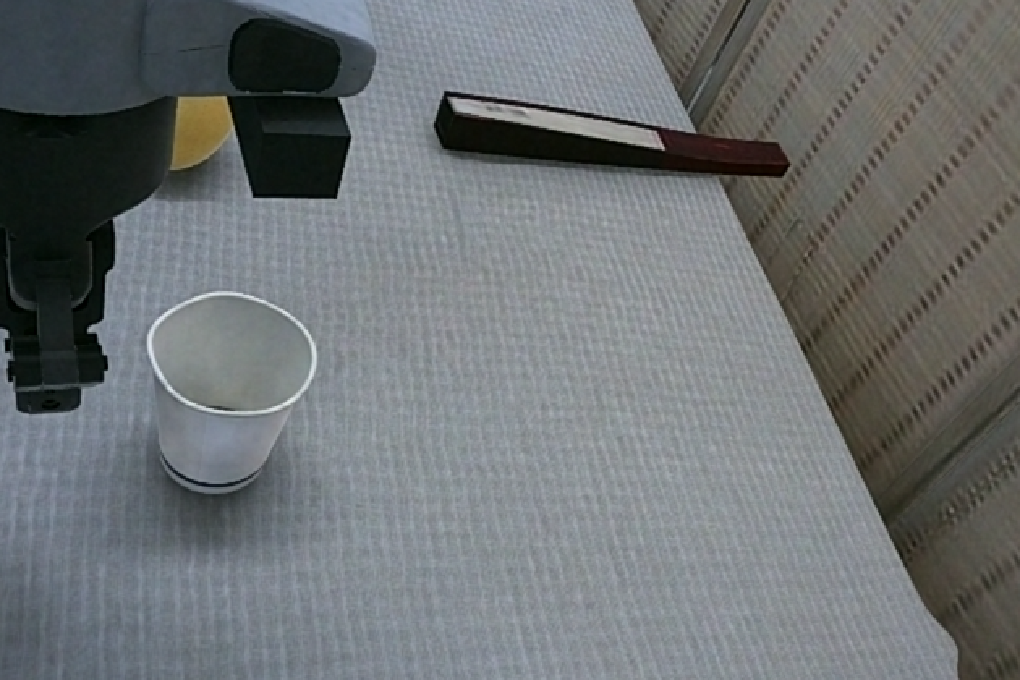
**The white cup: how wide, in centimeters? Format: JSON**
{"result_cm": 7.2}

**Depth to the white cup, please. Report lengths in centimeters. Format: JSON**
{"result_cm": 54.6}

